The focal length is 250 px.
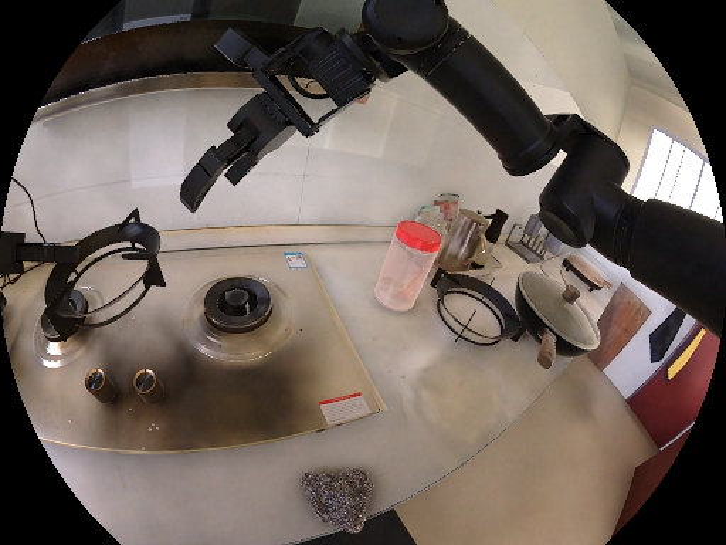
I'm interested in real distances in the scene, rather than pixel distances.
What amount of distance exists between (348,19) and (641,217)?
0.429m

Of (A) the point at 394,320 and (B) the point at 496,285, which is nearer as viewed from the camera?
(A) the point at 394,320

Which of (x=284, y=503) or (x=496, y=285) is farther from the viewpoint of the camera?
(x=496, y=285)

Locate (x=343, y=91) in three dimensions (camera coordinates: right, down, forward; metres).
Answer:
(-0.019, -0.180, 0.205)

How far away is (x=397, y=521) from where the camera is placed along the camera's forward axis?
463mm

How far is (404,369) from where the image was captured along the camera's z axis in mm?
425

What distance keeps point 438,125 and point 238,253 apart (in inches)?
26.44

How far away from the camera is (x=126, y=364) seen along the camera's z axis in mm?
253

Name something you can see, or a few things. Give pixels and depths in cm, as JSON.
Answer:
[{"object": "wok lid", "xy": [569, 310], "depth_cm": 49.7}, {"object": "metal pitcher", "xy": [451, 250], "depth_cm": 72.9}, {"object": "black pot support", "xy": [146, 232], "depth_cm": 33.2}, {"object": "grey steel wool scrubber", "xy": [348, 496], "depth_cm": 20.0}, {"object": "black wok", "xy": [522, 308], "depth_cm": 55.3}, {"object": "gray kitchen rack", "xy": [533, 220], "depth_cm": 99.8}]

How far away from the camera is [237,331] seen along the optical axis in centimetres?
37.1

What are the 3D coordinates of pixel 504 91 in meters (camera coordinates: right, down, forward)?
(0.128, -0.164, 0.160)

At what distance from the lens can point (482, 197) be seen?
36.34 inches

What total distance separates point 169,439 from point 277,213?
554 millimetres

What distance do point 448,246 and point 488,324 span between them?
268 millimetres

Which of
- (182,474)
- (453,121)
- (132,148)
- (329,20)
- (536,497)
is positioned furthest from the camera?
(536,497)

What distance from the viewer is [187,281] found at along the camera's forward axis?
0.438 metres

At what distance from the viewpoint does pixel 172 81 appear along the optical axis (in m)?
0.258

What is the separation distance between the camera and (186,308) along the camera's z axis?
1.245ft
